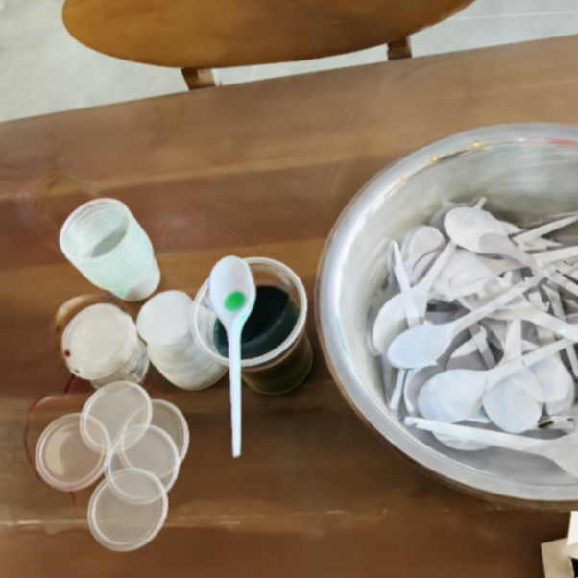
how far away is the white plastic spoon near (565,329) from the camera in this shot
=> approx. 54.0 cm
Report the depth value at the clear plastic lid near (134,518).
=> approx. 59.1 cm
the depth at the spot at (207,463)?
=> approx. 60.8 cm
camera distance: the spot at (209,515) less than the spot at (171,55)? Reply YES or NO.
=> YES
